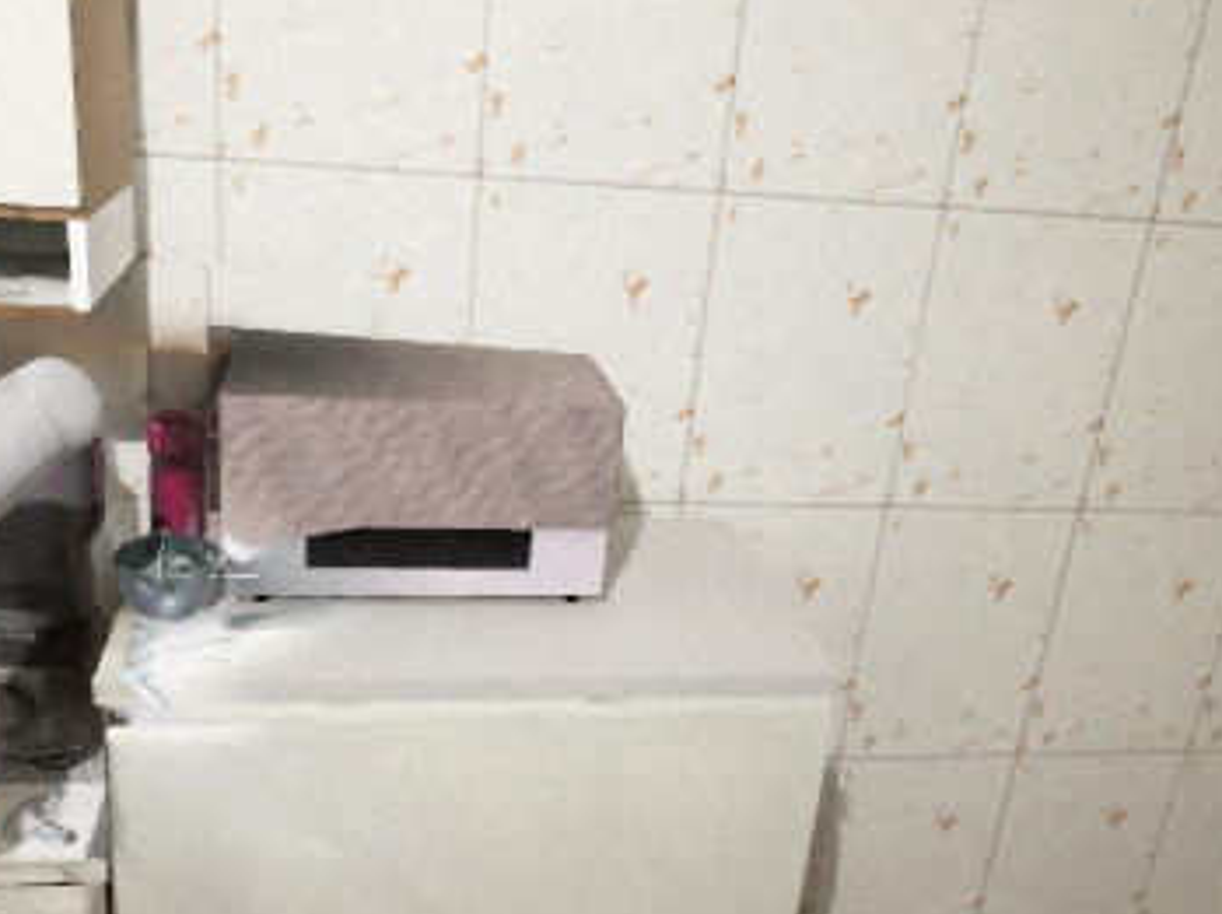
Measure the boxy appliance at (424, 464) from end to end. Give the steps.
Actual span: about 44.3 cm
Edges: (221, 464), (619, 464)
Span in the image = 619 - 221 = 398 px
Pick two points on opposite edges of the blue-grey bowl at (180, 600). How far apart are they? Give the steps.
Actual span: about 10.3 cm
Edges: (123, 591), (216, 564)
Span in the image = sqrt((216 - 123)^2 + (591 - 564)^2) = 97 px
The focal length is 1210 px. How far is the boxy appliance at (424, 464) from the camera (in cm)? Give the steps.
Distance from the camera = focal length * actual span / span in the image = 1210 * 44.3 / 398 = 134.7 cm
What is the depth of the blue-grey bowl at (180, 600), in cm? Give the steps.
Distance from the camera = focal length * actual span / span in the image = 1210 * 10.3 / 97 = 128.5 cm
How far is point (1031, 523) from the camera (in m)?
1.90
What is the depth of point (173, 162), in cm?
150.2
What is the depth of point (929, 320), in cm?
174.5
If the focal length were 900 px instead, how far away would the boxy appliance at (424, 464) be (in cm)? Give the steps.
Distance from the camera = focal length * actual span / span in the image = 900 * 44.3 / 398 = 100.2 cm
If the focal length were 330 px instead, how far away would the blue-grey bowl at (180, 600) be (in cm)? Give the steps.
Distance from the camera = focal length * actual span / span in the image = 330 * 10.3 / 97 = 35.0 cm
